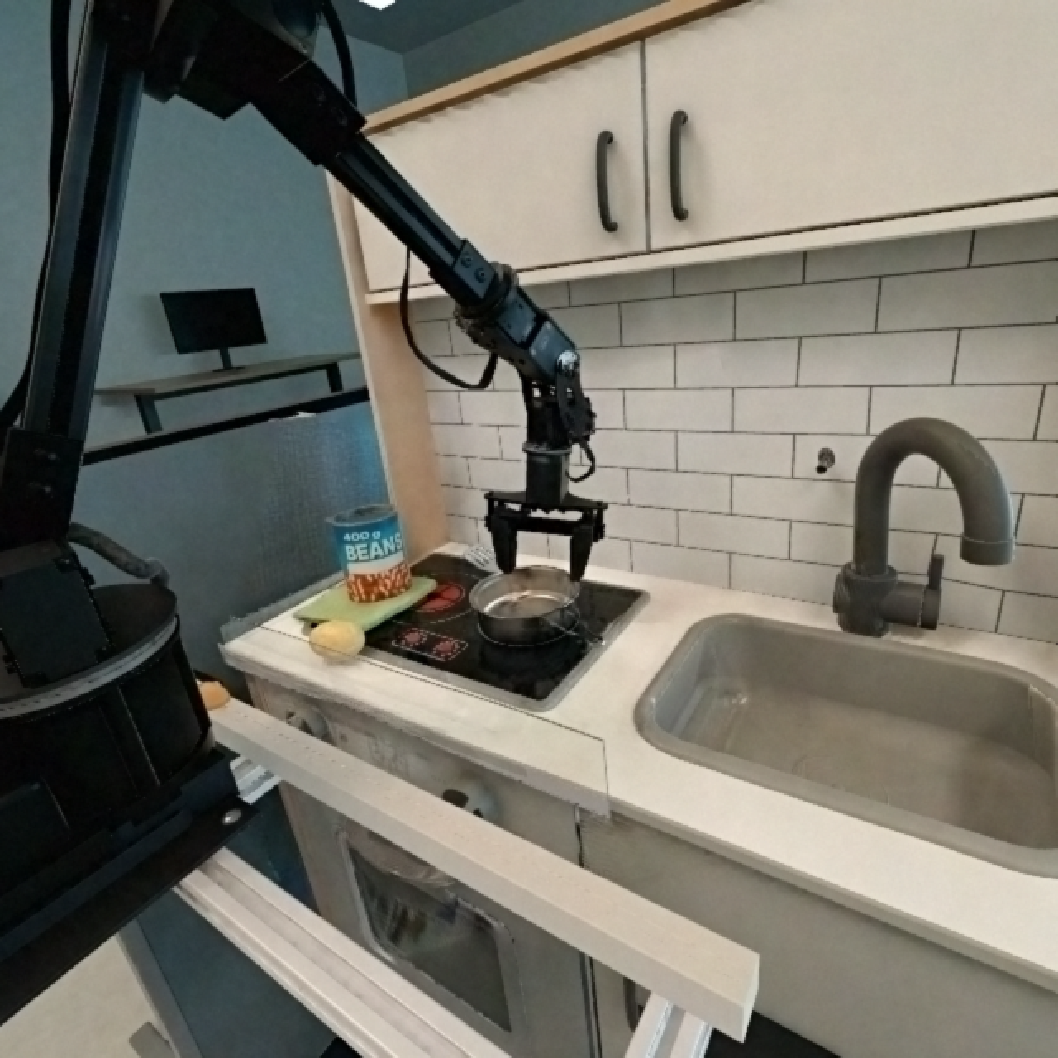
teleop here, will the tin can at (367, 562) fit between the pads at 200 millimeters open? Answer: Yes.
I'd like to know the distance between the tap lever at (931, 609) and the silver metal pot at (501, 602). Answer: 343 millimeters.
